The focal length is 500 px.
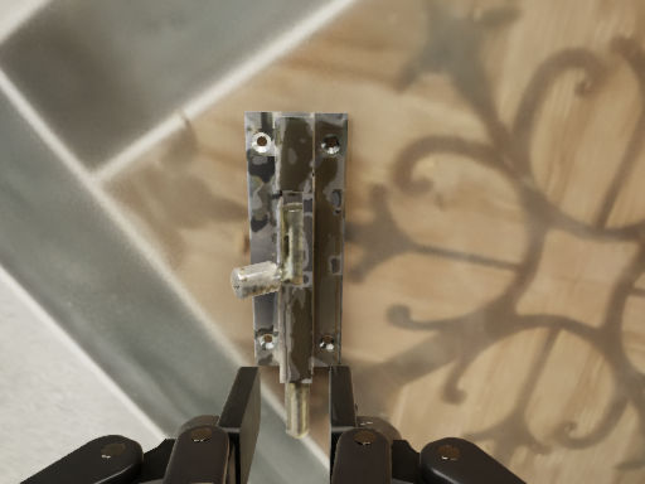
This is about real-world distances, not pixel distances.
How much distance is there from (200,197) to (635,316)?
0.166 meters

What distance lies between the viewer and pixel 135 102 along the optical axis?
163mm

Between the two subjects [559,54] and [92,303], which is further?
[92,303]

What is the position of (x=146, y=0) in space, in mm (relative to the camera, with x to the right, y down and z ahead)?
(-53, -73, 152)

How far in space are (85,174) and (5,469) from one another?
14.4cm

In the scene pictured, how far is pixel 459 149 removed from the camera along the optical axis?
0.547 feet

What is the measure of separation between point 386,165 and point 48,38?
11.3cm

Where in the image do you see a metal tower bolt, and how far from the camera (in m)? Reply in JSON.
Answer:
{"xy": [285, 165], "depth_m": 0.156}

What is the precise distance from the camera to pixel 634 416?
0.674 feet

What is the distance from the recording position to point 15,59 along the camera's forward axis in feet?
0.520

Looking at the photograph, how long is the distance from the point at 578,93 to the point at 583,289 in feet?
0.231

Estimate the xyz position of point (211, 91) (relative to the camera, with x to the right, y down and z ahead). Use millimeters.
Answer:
(-36, -48, 161)

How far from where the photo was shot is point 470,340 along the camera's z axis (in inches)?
7.62

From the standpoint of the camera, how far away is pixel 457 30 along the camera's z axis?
0.504 feet

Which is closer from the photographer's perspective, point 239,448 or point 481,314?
point 239,448

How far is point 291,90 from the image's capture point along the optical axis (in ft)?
0.527

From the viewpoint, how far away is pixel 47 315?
19.2 centimetres

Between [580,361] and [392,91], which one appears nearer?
[392,91]
